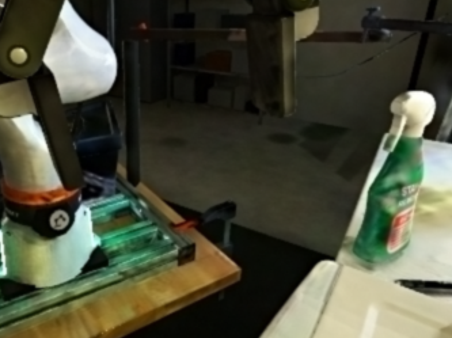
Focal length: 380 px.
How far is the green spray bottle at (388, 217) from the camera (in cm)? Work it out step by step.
True size ≈ 20.0 cm
Opposite edges: (375, 263), (411, 137)
Apparent size = √((411 - 375)² + (263 - 137)²) = 131 px
Depth = focal length · true size / apparent size = 380 · 20.0 / 131 = 58.0 cm
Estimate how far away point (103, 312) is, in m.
0.623
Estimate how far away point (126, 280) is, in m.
0.673
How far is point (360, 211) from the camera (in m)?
0.736
